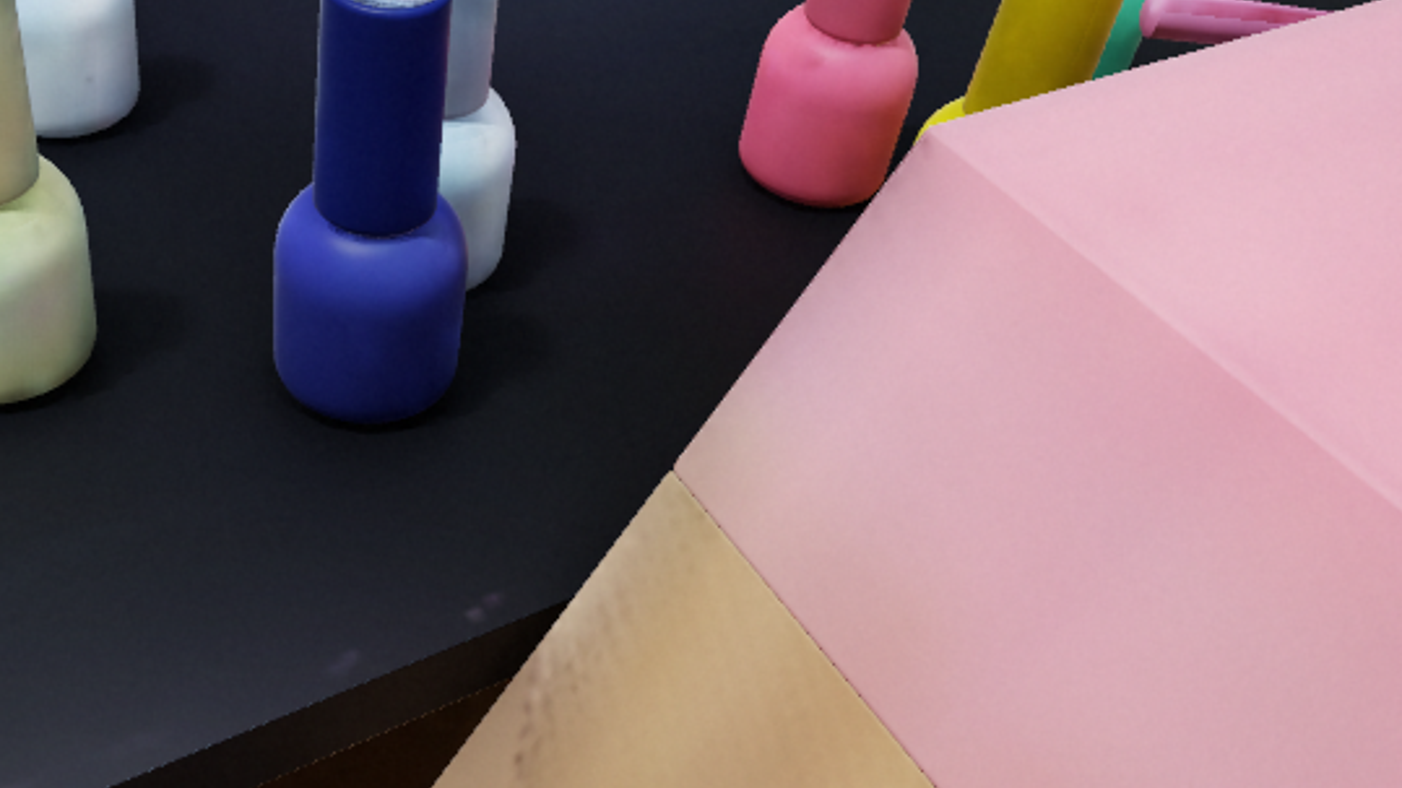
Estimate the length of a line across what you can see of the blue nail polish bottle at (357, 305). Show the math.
True size ≈ 3.1 cm
Edges: (273, 300), (462, 312)
Size in pixels = sqrt((462 - 273)^2 + (312 - 300)^2) = 189 px
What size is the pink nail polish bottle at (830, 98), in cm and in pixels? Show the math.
True size ≈ 3.4 cm
Edges: (803, 202), (845, 43)
Size in pixels = sqrt((845 - 803)^2 + (202 - 43)^2) = 164 px
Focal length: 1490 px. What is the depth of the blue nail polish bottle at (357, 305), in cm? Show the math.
Distance = focal length * true size / size in pixels = 1490 * 3.1 / 189 = 24.4 cm
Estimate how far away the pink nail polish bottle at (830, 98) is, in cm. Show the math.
Distance = focal length * true size / size in pixels = 1490 * 3.4 / 164 = 30.9 cm
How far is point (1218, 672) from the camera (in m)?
0.16
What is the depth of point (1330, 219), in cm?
18.4
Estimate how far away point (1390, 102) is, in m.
0.21
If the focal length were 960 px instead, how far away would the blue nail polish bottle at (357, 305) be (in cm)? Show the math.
Distance = focal length * true size / size in pixels = 960 * 3.1 / 189 = 15.7 cm
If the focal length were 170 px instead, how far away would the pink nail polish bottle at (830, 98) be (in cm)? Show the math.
Distance = focal length * true size / size in pixels = 170 * 3.4 / 164 = 3.5 cm
